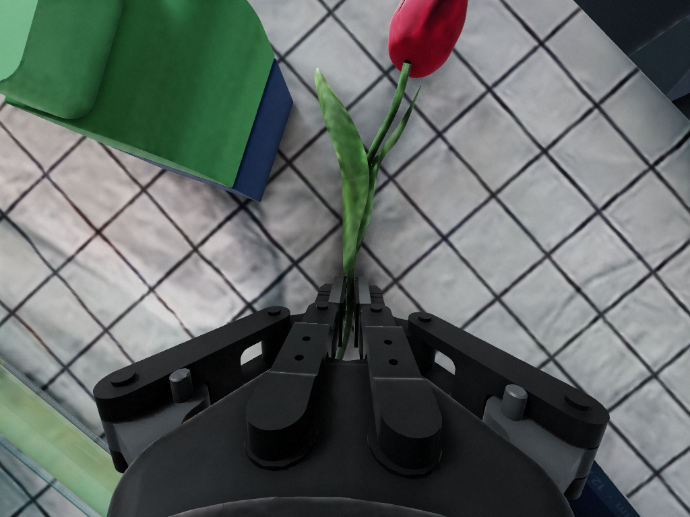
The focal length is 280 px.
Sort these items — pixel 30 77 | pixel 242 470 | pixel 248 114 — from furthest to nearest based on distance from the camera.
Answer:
pixel 248 114, pixel 30 77, pixel 242 470

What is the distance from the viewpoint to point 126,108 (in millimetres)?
88

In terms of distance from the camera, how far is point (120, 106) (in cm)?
8.8

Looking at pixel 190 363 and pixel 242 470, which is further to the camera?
pixel 190 363

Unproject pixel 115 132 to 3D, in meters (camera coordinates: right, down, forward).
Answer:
(-0.074, -0.041, 0.089)

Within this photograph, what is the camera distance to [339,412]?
6.4 centimetres

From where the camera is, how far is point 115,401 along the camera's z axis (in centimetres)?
6.6

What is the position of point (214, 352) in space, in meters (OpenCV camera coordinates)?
(-0.039, 0.028, 0.083)

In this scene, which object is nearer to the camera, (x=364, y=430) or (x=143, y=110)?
(x=364, y=430)

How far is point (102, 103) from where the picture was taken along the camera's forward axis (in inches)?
3.49

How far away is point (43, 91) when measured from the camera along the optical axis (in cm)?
7.6

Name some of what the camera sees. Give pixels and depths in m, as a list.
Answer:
- red tulip (408,37): 0.125 m

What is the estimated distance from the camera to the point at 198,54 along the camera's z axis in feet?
0.299

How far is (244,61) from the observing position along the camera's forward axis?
0.103 m

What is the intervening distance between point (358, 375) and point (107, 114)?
113 millimetres

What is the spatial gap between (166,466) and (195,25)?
0.397ft

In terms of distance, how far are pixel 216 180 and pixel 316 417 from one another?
0.096 meters
